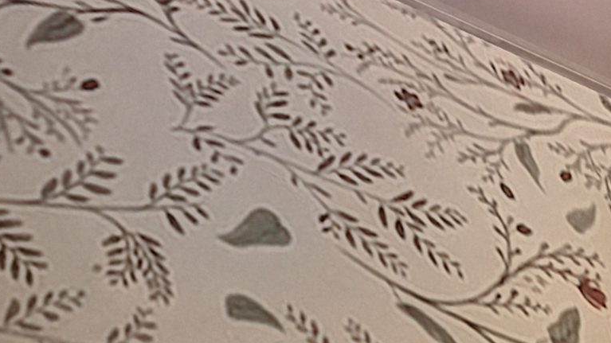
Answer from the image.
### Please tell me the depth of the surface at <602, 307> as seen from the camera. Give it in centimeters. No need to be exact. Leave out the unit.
45

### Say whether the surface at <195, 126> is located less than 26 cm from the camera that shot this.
no

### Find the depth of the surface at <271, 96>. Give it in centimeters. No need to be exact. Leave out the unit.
43

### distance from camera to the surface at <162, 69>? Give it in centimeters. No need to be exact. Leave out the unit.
41

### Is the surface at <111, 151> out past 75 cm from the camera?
no

